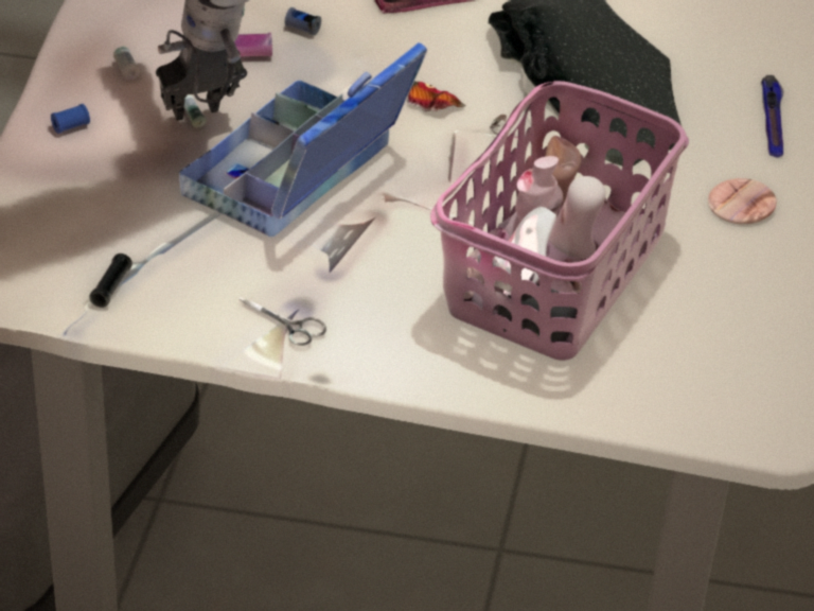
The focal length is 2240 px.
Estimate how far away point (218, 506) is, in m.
2.956
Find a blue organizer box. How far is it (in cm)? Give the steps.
Location: (265, 164)
Edge pixels: (217, 210), (423, 44)
Size in the image = √((423 − 217)² + (210 − 44)²) = 265 px
True size ≈ 26.0 cm
Distance from the camera = focal length × true size / size in the image = 2240 × 26.0 / 265 = 219.8 cm
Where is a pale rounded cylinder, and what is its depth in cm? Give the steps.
Location: (578, 221)
Edge pixels: (568, 255), (594, 178)
Size in the image = √((594 − 568)² + (255 − 178)²) = 81 px
True size ≈ 8.0 cm
Distance from the camera = focal length × true size / size in the image = 2240 × 8.0 / 81 = 221.2 cm
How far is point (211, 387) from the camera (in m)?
3.119
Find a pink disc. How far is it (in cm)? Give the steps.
Location: (726, 199)
Edge pixels: (708, 201), (776, 201)
Size in the image = 776 − 708 = 68 px
True size ≈ 7.0 cm
Distance from the camera = focal length × true size / size in the image = 2240 × 7.0 / 68 = 230.6 cm
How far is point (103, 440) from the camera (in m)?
2.355
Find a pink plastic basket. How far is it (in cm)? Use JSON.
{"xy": [584, 274], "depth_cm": 199.0}
